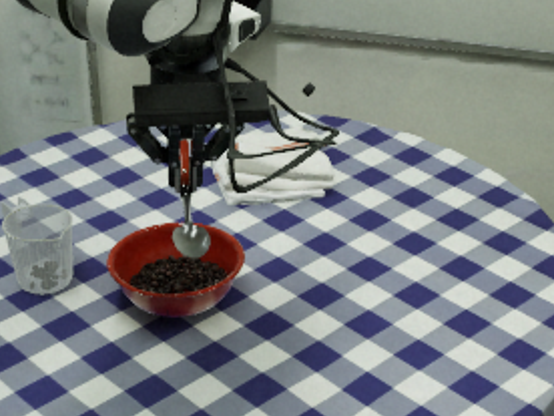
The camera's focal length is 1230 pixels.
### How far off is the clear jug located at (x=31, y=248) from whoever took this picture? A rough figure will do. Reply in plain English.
About 147 cm from the camera.

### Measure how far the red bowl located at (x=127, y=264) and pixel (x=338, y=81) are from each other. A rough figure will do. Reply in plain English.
That's roughly 130 cm.

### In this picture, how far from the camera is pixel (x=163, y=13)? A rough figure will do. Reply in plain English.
Maybe 115 cm.

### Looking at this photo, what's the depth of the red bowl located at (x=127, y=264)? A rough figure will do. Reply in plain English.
Roughly 152 cm.

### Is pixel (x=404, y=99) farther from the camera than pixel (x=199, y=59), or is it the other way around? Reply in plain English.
Looks like pixel (x=404, y=99).

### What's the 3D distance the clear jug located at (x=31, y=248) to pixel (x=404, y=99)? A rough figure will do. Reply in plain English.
Close to 138 cm.

